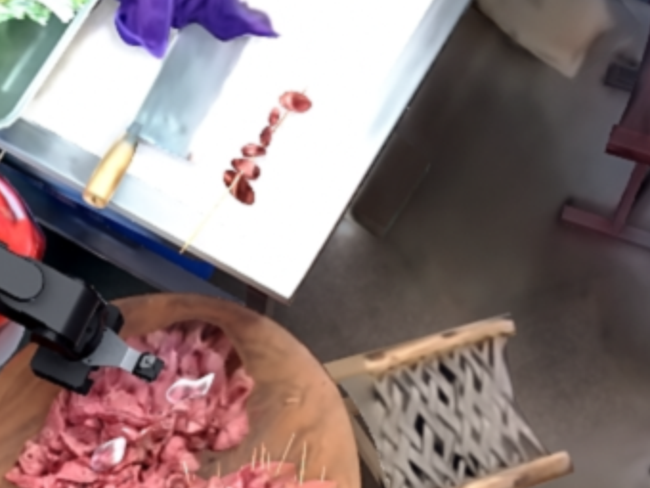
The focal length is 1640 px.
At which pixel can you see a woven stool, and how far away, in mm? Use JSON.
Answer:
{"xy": [423, 460], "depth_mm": 2135}

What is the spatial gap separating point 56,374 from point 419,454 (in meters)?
0.542

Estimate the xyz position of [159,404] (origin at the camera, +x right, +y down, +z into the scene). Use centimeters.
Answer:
(-19.7, 19.2, 196.8)

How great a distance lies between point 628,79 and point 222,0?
0.856m

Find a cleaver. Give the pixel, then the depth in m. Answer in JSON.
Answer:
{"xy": [201, 92], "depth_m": 1.998}

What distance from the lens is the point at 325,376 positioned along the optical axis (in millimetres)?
2047

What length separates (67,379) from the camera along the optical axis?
5.970 ft

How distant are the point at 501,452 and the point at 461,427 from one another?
0.062 metres

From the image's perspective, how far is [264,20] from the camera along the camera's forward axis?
2.023 m

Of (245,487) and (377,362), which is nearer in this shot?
(245,487)

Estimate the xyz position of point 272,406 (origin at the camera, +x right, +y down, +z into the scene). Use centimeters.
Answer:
(-6.5, 20.0, 202.8)

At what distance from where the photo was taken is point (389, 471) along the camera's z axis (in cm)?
212.7

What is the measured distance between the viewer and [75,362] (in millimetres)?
1827

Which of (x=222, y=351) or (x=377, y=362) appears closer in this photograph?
(x=222, y=351)

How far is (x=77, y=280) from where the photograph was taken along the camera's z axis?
1.757 m

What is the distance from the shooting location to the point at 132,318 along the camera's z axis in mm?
2054

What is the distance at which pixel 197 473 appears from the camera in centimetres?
199.3

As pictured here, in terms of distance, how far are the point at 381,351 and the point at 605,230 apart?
0.512 m

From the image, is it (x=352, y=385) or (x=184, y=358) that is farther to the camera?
(x=352, y=385)
